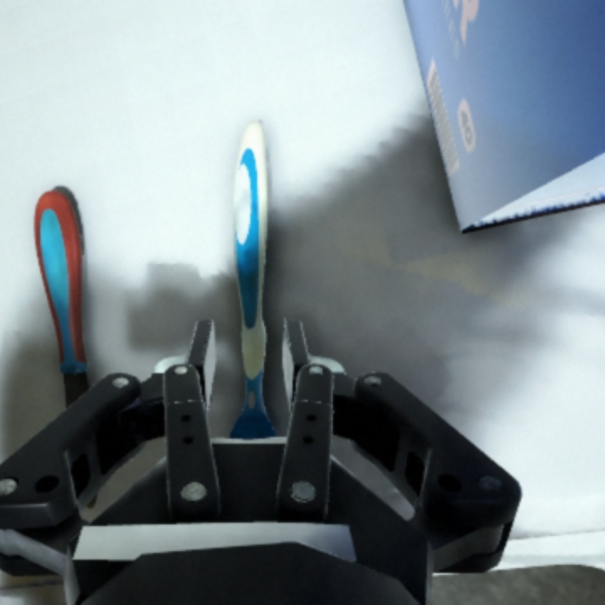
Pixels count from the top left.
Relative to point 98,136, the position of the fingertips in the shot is lower.
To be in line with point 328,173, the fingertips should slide 0.036 m to the right.
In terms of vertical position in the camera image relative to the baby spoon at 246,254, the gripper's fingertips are further down.
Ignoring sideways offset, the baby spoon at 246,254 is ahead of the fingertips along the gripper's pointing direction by 0.021 m.
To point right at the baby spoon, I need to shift 0.001 m to the left and 0.031 m up.
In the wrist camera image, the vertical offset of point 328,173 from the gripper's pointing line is 0.062 m up.
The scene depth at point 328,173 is 0.224 m.
